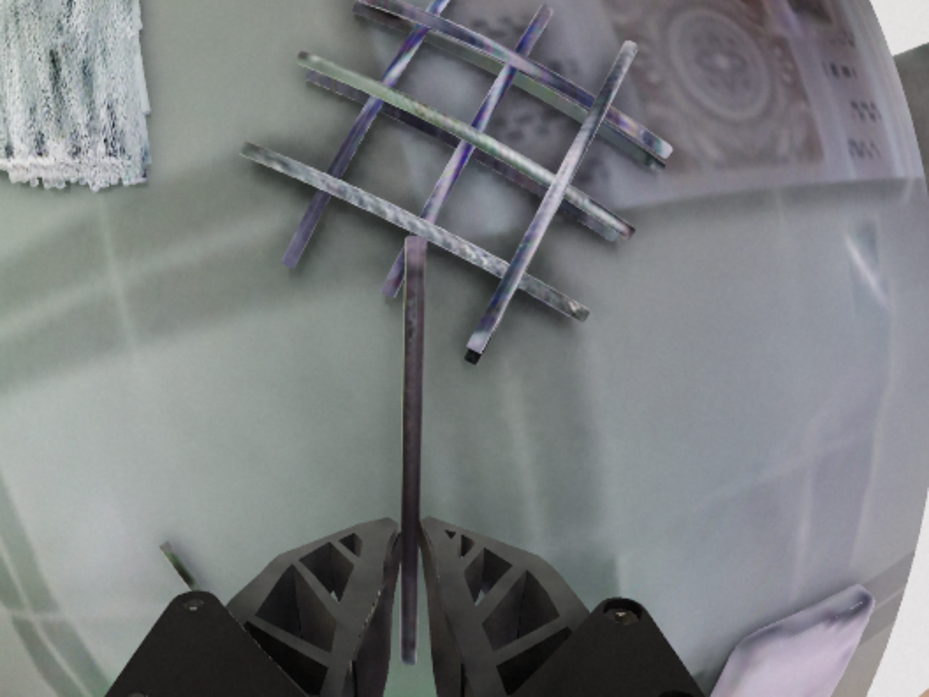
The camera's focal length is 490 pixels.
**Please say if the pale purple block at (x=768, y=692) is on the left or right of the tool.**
right

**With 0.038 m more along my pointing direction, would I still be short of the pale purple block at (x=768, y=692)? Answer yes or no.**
no

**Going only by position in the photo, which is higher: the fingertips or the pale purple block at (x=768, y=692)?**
the fingertips

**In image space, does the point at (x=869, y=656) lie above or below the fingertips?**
below

